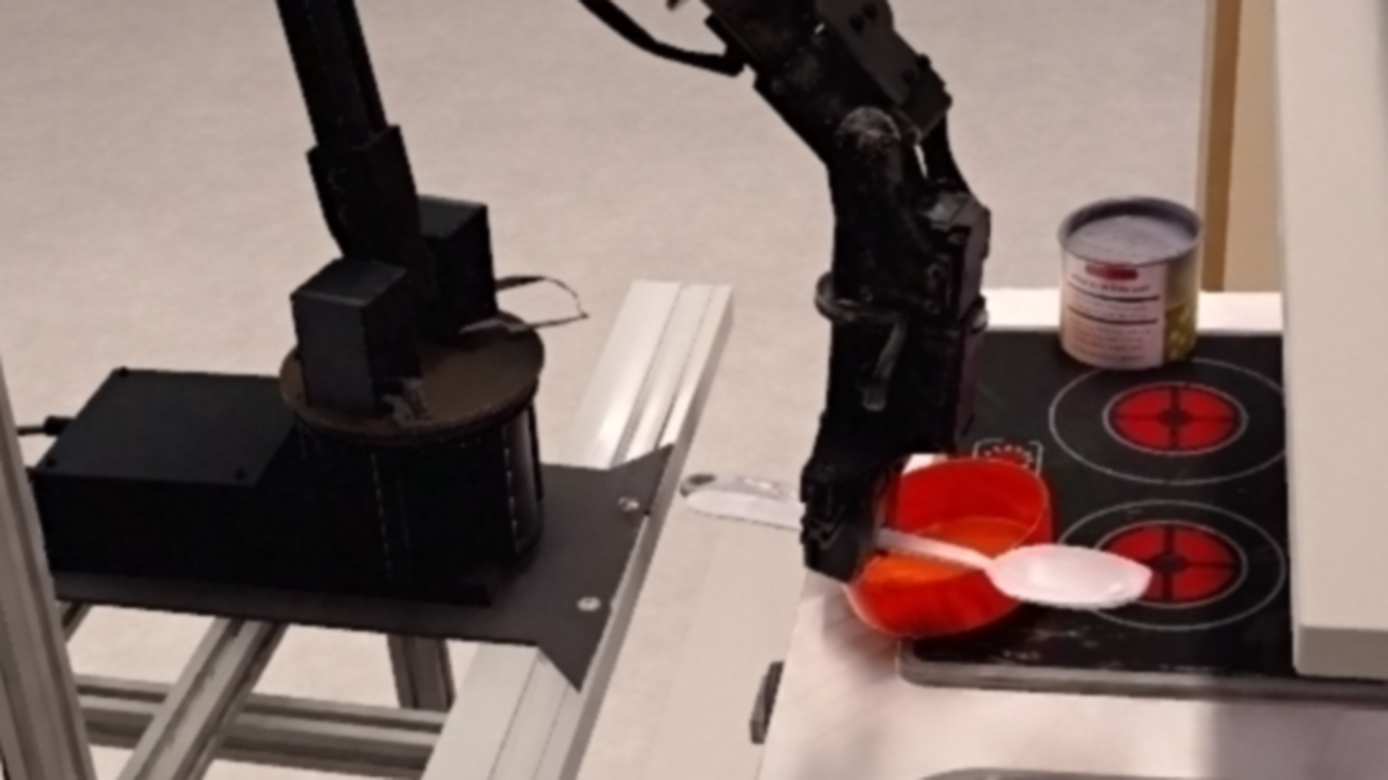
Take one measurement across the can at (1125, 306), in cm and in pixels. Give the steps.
True span ≈ 6.1 cm
Edge pixels: (1060, 306), (1198, 306)
Span in pixels = 1198 − 1060 = 138 px
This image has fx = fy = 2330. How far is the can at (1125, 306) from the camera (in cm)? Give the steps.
Distance = focal length × true span / span in pixels = 2330 × 6.1 / 138 = 103.0 cm
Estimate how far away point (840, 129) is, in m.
0.731
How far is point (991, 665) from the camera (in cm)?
88.8
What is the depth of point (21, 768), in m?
0.742
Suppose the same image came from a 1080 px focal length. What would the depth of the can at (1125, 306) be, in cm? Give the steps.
Distance = focal length × true span / span in pixels = 1080 × 6.1 / 138 = 47.7 cm
